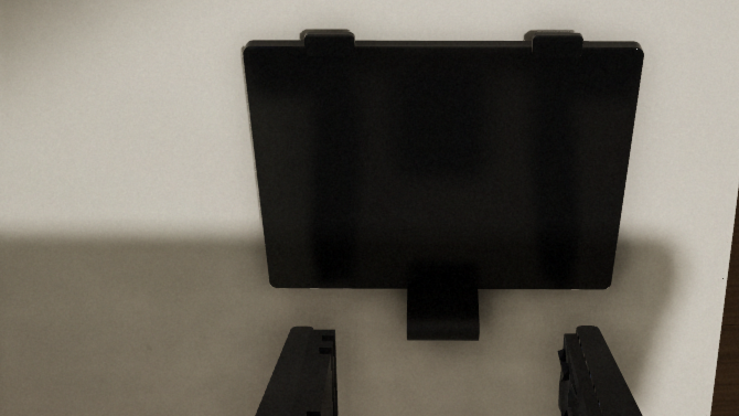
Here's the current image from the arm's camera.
1. In gripper terms, how much left/right and up/down until the tool tip points at the black battery cover at [528, 187]?
a) right by 0.01 metres, then up by 0.03 metres b) right by 0.01 metres, then down by 0.03 metres
a
2. Needed: the hand-frame displacement taking the fingertips to the spot at [17, 152].
a) left by 0.07 metres, then up by 0.04 metres, then forward by 0.01 metres b) right by 0.07 metres, then up by 0.04 metres, then forward by 0.01 metres c) right by 0.07 metres, then down by 0.04 metres, then forward by 0.01 metres d) left by 0.07 metres, then down by 0.04 metres, then forward by 0.01 metres
a
3. What's the remaining forward stroke to the spot at [258, 361]?
a) 0.07 metres b) 0.02 metres c) 0.04 metres d) 0.13 metres
b
4. I need to center on the spot at [258, 361]. Shift left or right?
a) left b) right
a
5. In this picture, how far from the camera is the black battery cover at [528, 187]?
a) 0.07 metres b) 0.11 metres c) 0.16 metres
c
